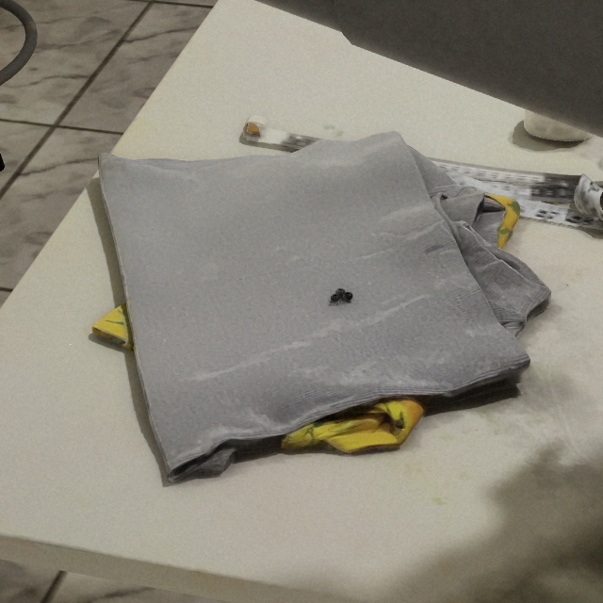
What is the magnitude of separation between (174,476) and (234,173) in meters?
0.32

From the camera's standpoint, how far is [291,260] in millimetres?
1316

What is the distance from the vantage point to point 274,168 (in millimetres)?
1404

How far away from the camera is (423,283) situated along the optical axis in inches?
50.47

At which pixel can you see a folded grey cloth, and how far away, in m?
[238, 373], 1.217 m

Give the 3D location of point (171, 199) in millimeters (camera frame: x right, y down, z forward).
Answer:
(-94, -73, 1388)

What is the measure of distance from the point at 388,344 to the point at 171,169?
26.7cm

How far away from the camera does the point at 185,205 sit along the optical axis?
54.36 inches

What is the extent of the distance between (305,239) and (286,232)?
15 millimetres

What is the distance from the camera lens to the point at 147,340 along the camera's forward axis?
1.25 m

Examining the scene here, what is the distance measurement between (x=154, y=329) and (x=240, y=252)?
0.10 m

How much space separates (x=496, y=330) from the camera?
4.061 ft

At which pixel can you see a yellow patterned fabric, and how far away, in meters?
[398,418], 1.181 meters

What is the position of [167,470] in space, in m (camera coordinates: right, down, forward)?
(-0.081, 0.102, 1.165)

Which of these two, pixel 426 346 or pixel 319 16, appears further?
pixel 426 346

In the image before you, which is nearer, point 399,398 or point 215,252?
point 399,398

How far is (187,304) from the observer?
1287 mm

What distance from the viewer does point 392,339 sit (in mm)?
1240
